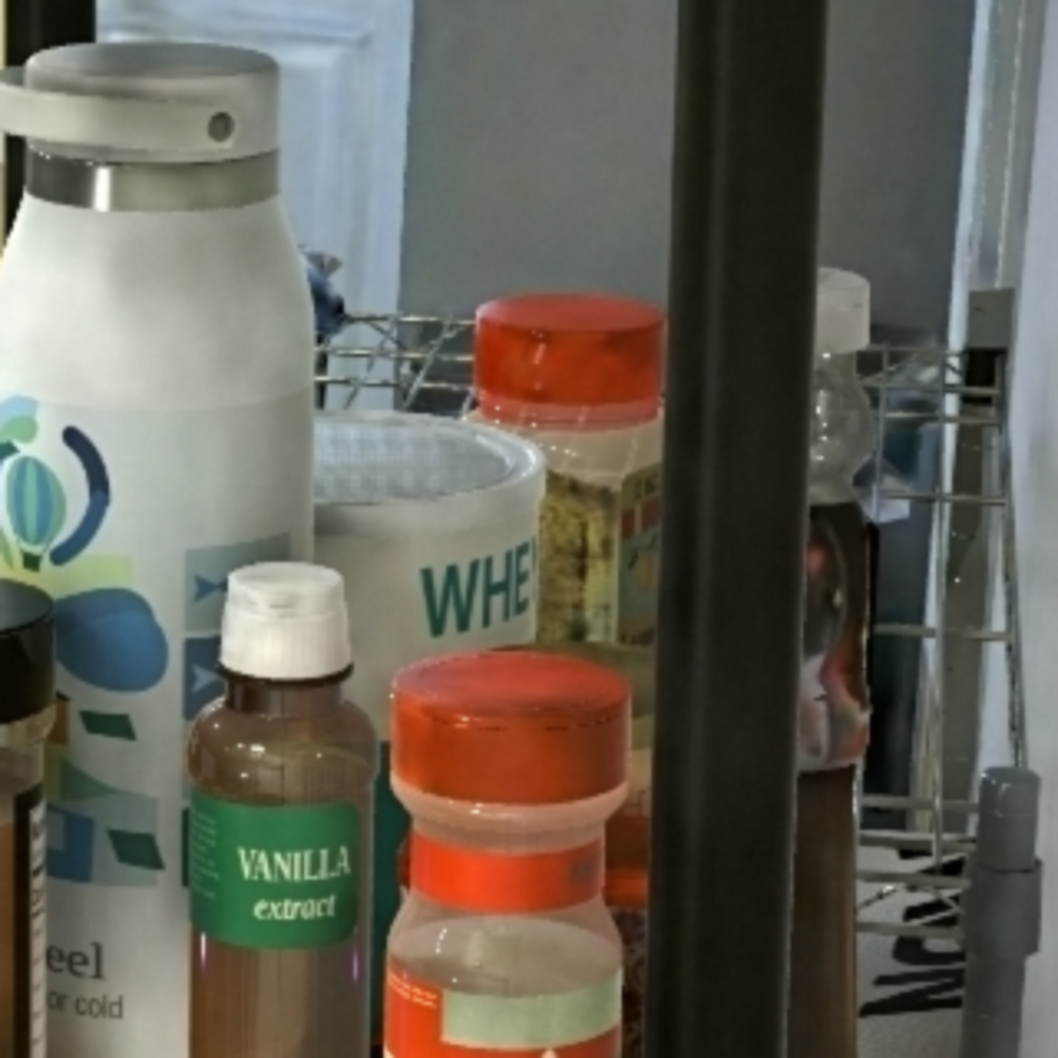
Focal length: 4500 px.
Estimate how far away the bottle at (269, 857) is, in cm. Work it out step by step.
Physical size ≈ 4.2 cm
Edge pixels: (189, 857), (373, 857)
Apparent size = 373 − 189 = 184 px
Depth = focal length × physical size / apparent size = 4500 × 4.2 / 184 = 102.7 cm
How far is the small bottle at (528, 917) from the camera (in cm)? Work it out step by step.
Physical size ≈ 4.8 cm
Edge pixels: (397, 914), (614, 919)
Apparent size = √((614 − 397)² + (919 − 914)²) = 217 px
Depth = focal length × physical size / apparent size = 4500 × 4.8 / 217 = 99.5 cm
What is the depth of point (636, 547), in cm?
127.8
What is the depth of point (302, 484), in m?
1.051
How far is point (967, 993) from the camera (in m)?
1.609
